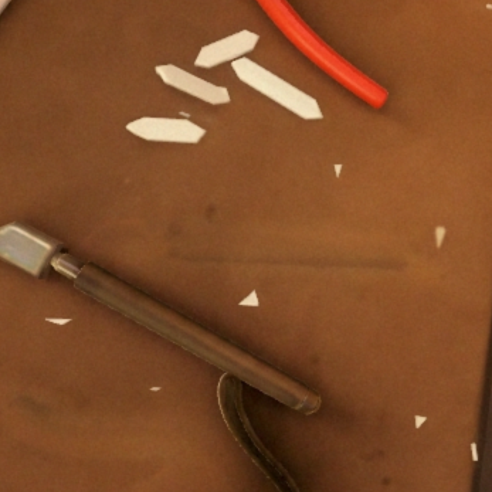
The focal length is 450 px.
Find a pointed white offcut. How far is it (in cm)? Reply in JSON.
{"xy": [248, 68], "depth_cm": 24.2}
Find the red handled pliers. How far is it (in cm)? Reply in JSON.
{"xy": [282, 16], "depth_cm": 24.1}
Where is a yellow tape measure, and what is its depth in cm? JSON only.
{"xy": [228, 393], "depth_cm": 21.8}
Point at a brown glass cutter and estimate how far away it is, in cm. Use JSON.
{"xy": [162, 319], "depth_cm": 20.8}
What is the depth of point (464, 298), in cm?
26.4
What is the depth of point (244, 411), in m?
0.22
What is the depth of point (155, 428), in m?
0.22
